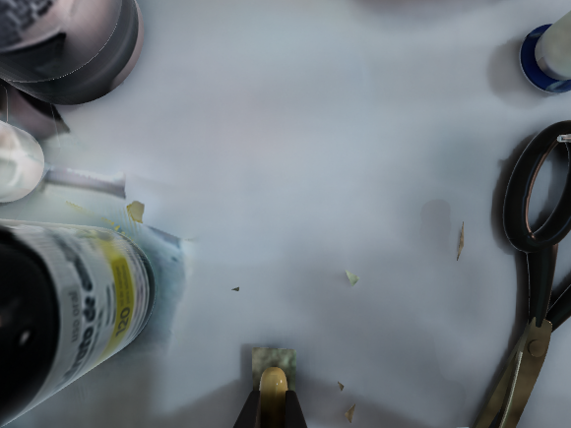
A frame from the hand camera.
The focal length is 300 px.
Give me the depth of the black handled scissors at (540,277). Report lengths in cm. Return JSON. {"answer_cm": 11.9}
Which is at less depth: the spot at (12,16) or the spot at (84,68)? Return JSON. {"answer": "spot at (12,16)"}
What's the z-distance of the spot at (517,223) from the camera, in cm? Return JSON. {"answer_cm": 11.9}
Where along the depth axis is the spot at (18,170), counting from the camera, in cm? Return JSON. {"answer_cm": 11.7}
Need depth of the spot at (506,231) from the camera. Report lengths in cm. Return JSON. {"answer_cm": 12.3}
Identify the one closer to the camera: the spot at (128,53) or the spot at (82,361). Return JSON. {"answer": "spot at (82,361)"}
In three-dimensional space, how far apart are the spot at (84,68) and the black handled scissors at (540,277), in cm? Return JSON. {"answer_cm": 19.5}
